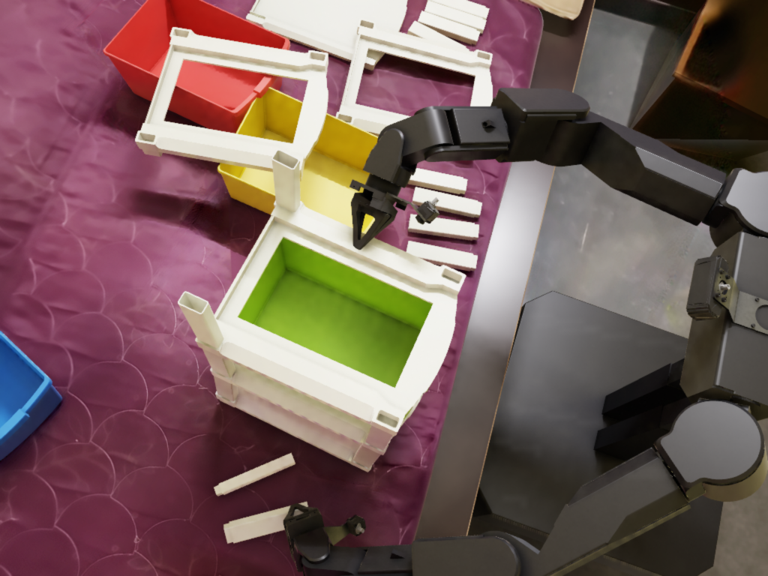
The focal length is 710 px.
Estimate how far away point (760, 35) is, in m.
2.106
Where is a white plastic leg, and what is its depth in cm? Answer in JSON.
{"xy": [276, 521], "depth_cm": 134.9}
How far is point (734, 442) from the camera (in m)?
0.972
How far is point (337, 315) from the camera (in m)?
1.330
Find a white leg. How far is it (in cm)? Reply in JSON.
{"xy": [440, 27], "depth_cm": 182.5}
